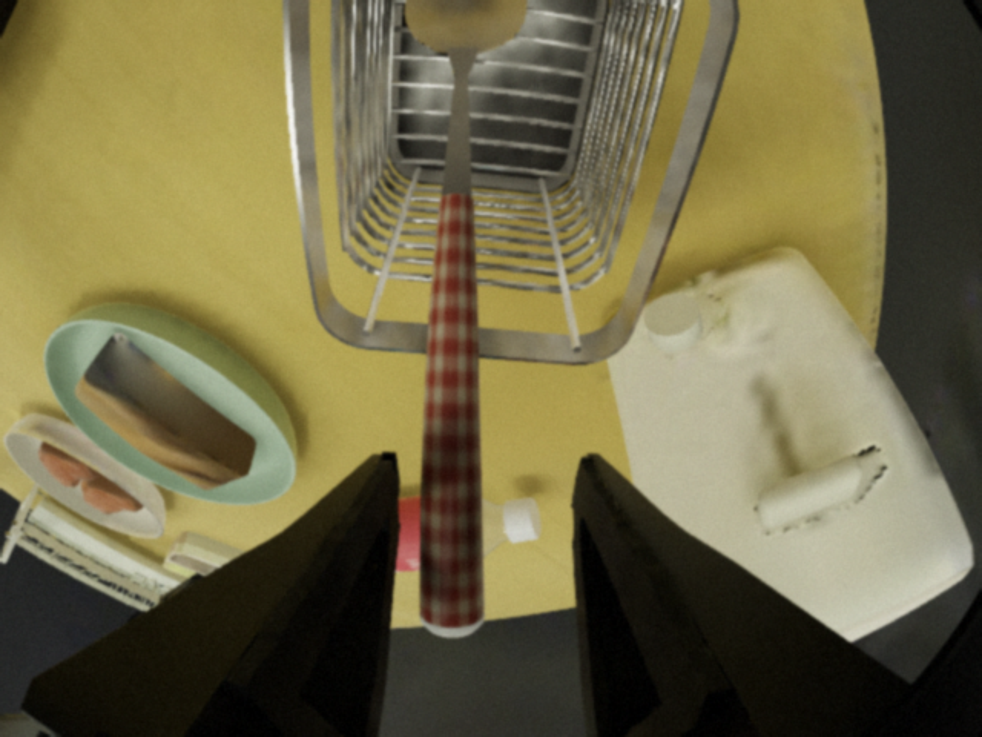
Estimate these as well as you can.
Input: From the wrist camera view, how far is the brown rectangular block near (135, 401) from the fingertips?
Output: 24.6 cm
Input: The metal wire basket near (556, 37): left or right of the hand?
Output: right
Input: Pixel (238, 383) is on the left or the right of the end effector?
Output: left
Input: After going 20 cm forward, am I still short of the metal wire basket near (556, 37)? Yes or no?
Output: no
